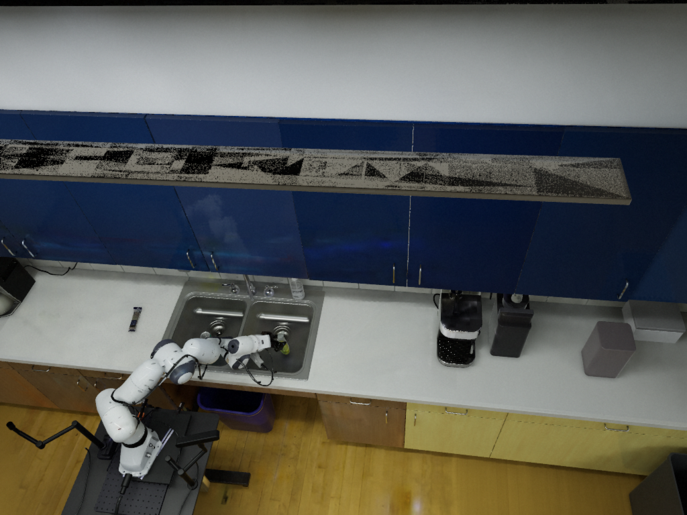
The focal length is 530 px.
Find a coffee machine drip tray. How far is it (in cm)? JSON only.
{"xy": [454, 355], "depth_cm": 262.6}
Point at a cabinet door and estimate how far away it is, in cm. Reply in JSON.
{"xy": [440, 432], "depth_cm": 287.7}
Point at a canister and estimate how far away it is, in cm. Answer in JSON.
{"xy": [607, 357], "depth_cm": 240.0}
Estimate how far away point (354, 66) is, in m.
1.529
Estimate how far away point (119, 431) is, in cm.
215.4
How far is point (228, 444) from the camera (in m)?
3.339
